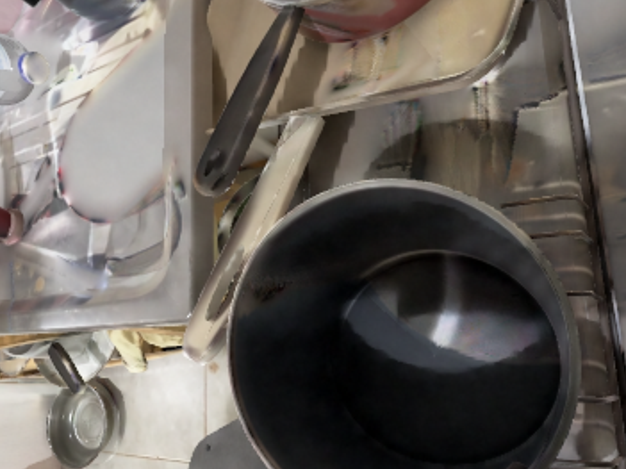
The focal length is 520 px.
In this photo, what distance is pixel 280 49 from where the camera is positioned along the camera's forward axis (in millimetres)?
347

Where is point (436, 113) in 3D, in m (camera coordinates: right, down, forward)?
(0.089, -0.093, 0.438)

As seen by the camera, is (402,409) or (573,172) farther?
(573,172)

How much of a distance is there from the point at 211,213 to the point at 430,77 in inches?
7.32

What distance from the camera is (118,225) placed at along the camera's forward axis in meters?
0.427

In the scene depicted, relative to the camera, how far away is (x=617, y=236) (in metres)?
0.359

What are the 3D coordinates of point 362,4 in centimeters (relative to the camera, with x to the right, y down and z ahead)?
(2.8, -15.1, 36.6)

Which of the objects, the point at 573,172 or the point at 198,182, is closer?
the point at 198,182

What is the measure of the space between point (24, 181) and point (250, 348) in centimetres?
37.0

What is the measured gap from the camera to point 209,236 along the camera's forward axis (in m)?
0.406

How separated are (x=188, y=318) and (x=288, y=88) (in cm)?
20.7

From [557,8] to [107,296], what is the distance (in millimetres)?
384

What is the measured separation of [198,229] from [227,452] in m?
0.618

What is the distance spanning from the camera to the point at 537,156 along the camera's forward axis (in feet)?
1.312

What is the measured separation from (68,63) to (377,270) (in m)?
0.380

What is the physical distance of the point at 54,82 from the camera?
1.672 ft

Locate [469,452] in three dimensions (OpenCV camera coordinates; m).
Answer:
(0.088, 0.130, 0.325)

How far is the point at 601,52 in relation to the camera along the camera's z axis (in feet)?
1.274

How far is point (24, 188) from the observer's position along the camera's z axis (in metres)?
0.497

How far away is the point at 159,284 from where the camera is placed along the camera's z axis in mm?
391
